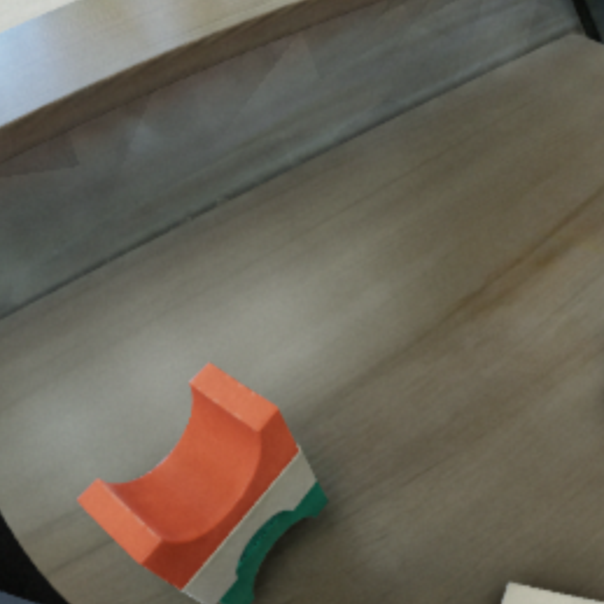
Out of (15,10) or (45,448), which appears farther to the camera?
(15,10)

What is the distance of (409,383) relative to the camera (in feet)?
0.892

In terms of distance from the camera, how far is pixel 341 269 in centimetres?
32.6

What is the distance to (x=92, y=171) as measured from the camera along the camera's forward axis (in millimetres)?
359

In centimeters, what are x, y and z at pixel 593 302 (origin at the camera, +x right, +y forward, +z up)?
(14.0, 27.5, -0.4)

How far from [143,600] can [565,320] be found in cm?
22.6

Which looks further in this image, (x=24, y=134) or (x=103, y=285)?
(x=103, y=285)

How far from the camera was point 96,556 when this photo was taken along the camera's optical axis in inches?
9.67

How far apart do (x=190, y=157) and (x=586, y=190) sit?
243 millimetres

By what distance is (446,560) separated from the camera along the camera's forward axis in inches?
8.53

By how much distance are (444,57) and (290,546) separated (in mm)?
351

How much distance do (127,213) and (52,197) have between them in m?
0.048

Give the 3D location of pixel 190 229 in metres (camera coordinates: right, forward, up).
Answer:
(-0.069, 0.372, 0.042)

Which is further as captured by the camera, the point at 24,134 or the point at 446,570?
the point at 24,134

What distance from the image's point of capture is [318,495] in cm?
23.3

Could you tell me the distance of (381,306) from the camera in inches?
11.97

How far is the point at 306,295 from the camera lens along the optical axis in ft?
1.048

